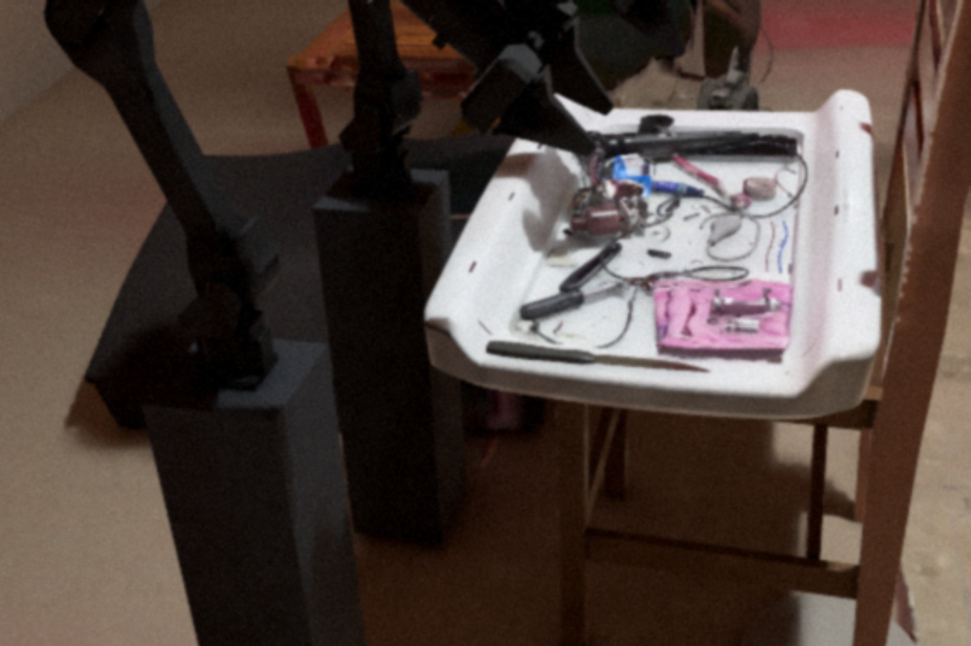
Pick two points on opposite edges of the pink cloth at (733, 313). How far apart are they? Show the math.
True size ≈ 13.0 cm
Opposite edges: (655, 313), (791, 313)
Size in pixels = 791 − 655 = 136 px
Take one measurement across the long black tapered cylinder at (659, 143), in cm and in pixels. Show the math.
True size ≈ 18.4 cm
Opposite edges: (602, 146), (741, 141)
Size in pixels = √((741 − 602)² + (146 − 141)²) = 139 px
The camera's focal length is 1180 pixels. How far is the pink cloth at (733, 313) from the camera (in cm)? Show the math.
Distance from the camera = focal length × true size / size in pixels = 1180 × 13.0 / 136 = 112.8 cm
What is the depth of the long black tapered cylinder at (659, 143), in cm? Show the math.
Distance from the camera = focal length × true size / size in pixels = 1180 × 18.4 / 139 = 156.2 cm
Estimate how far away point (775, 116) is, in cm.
160.4
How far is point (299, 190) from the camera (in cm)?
224.5
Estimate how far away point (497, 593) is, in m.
1.678
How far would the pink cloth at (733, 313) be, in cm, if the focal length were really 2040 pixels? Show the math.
Distance from the camera = focal length × true size / size in pixels = 2040 × 13.0 / 136 = 195.0 cm
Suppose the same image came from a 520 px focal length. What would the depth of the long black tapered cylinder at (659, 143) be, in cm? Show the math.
Distance from the camera = focal length × true size / size in pixels = 520 × 18.4 / 139 = 68.8 cm
